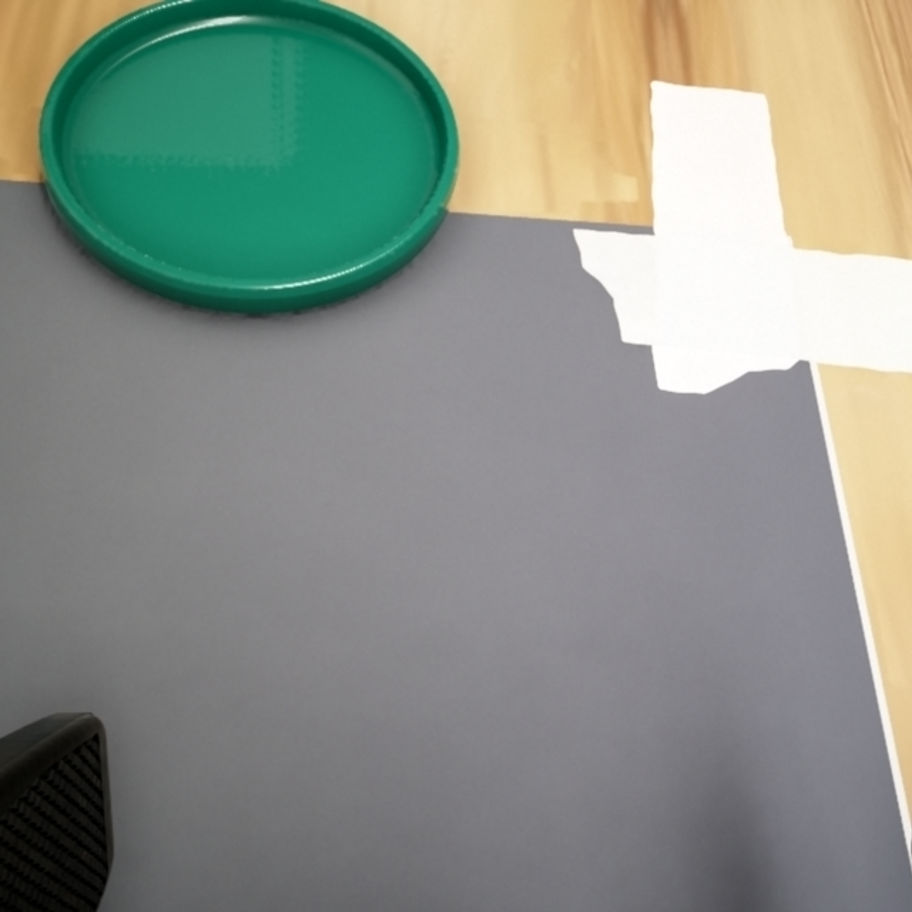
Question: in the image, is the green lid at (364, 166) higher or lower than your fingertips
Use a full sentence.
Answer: The green lid at (364, 166) is higher in the image.

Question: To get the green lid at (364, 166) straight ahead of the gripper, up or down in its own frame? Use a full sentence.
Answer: In the end effector's frame, pointing straight at the green lid at (364, 166) requires the gripper to move up.

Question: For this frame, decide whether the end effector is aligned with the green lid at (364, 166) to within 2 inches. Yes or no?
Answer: No

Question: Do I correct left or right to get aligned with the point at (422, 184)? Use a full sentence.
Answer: Measured against the claw, the point at (422, 184) lies left.

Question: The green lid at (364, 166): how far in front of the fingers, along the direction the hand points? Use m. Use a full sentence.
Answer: The axial distance from the jaws to the green lid at (364, 166) is 0.124 meters.

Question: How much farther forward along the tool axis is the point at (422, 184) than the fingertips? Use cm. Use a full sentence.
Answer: The axial distance from the jaws to the point at (422, 184) is 12.3 centimeters.

